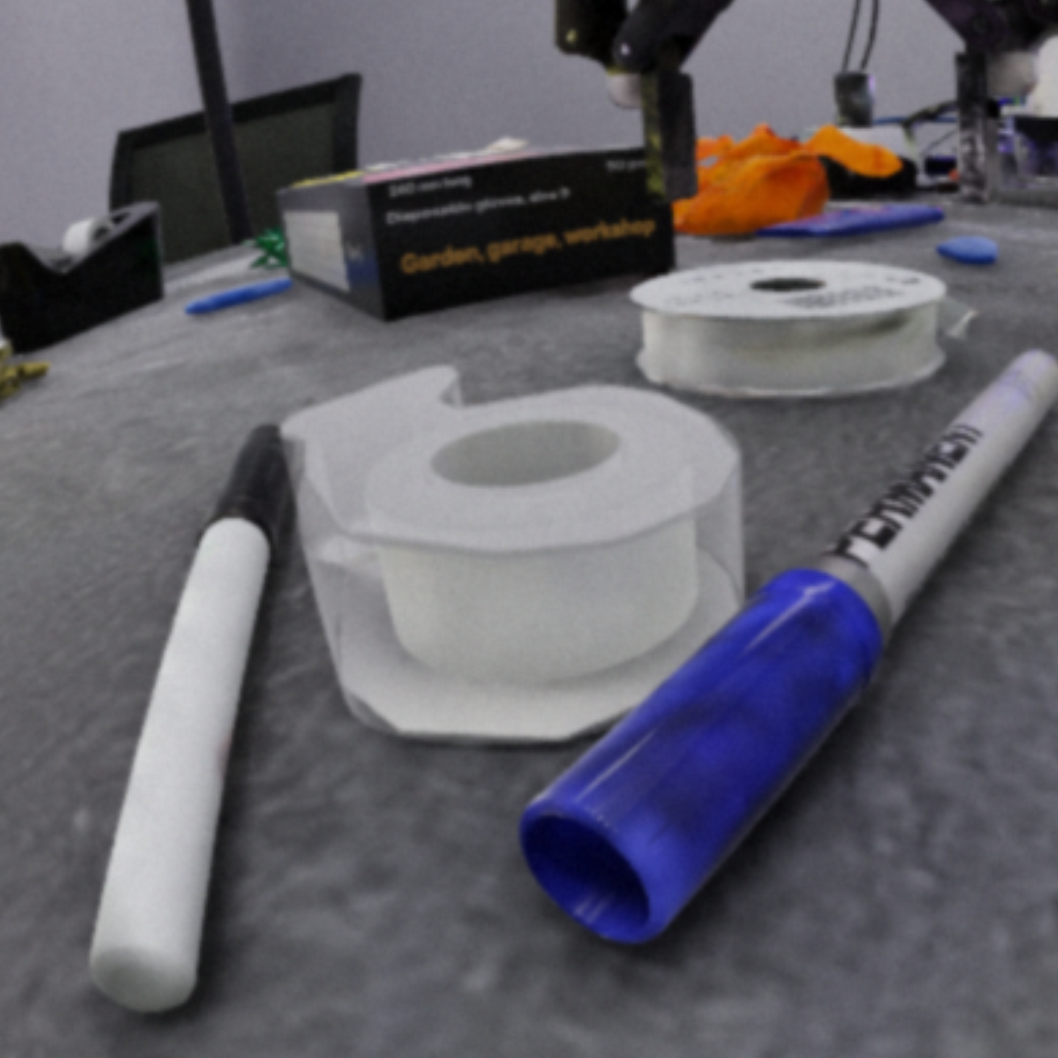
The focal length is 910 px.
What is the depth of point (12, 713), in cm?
10.9
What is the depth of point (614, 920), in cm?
7.1
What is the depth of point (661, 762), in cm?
7.0
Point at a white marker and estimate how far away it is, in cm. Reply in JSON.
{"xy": [181, 756], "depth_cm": 8.2}
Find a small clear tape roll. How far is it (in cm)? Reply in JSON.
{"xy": [633, 538], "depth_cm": 9.0}
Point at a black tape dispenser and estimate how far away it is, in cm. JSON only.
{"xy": [110, 290], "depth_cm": 47.1}
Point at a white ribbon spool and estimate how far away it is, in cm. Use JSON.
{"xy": [822, 342], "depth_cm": 19.3}
